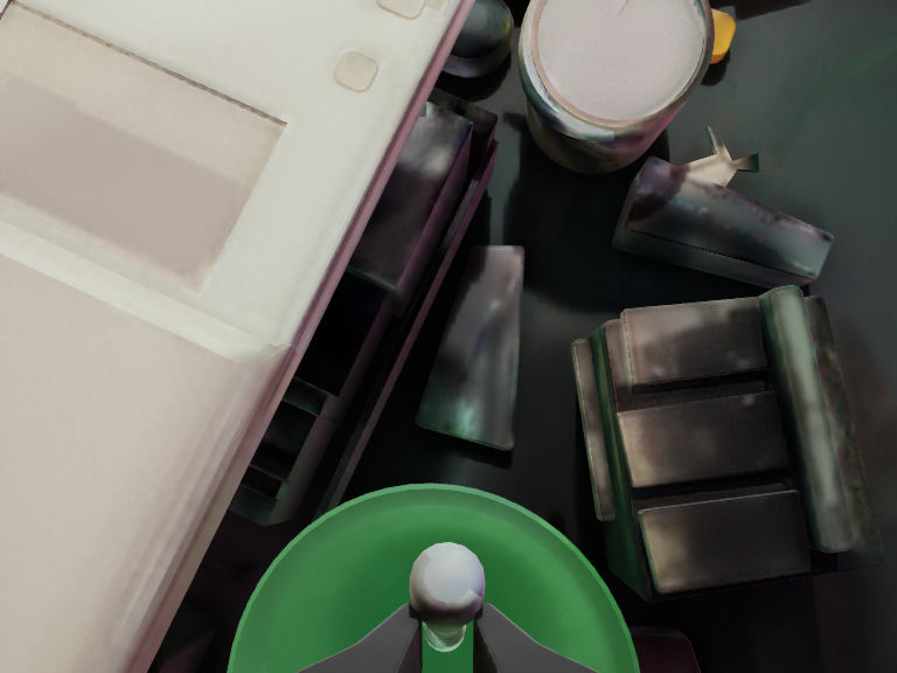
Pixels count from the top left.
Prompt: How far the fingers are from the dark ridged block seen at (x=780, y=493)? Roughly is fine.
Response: roughly 12 cm

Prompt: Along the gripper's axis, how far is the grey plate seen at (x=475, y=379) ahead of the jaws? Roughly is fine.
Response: Something like 16 cm.

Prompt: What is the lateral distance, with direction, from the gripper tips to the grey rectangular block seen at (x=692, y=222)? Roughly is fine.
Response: 7 cm right to line up with the grey rectangular block seen at (x=692, y=222).

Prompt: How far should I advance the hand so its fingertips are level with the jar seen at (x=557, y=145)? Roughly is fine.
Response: That'd be 18 cm.

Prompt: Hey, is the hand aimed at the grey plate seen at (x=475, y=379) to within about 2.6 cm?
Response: yes

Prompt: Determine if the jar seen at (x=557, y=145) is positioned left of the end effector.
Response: no

